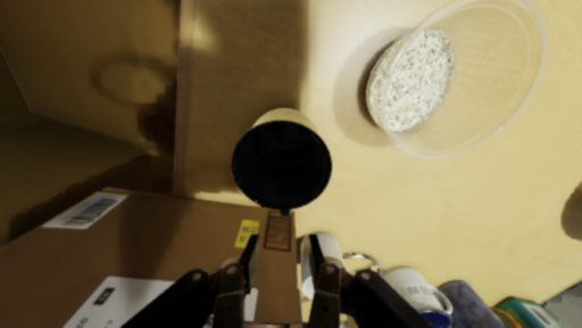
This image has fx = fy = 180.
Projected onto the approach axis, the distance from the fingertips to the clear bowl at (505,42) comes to 35 millimeters.
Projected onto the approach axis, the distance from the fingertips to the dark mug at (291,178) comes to 105 millimeters.
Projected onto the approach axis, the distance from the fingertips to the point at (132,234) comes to 73 millimeters.
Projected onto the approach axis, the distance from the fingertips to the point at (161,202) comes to 135 millimeters.
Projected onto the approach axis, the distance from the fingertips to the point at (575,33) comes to 81 millimeters.
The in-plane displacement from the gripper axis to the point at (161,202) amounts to 201 millimeters left and 11 millimeters down.
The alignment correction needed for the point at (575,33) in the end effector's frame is 332 millimeters right and 208 millimeters up.
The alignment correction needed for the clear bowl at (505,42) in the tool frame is 202 millimeters right and 176 millimeters up.
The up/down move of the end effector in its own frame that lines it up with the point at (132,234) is 31 millimeters down.
